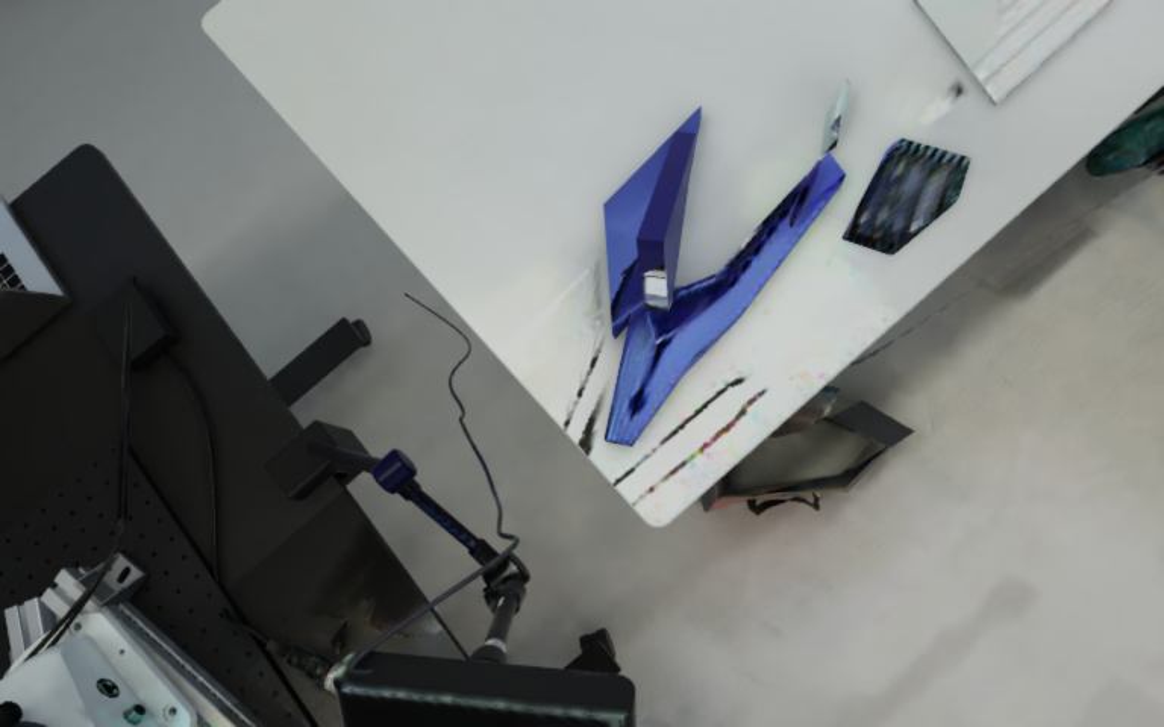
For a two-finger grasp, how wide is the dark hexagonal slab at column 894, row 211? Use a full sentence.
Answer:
The dark hexagonal slab at column 894, row 211 is roughly 6.9 centimetres across.
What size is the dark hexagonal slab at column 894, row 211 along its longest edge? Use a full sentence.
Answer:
Lengthwise, the dark hexagonal slab at column 894, row 211 comes in at around 11.5 centimetres.
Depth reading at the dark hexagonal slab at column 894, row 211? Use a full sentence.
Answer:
The distance between the lens and the dark hexagonal slab at column 894, row 211 is 76.0 centimetres.
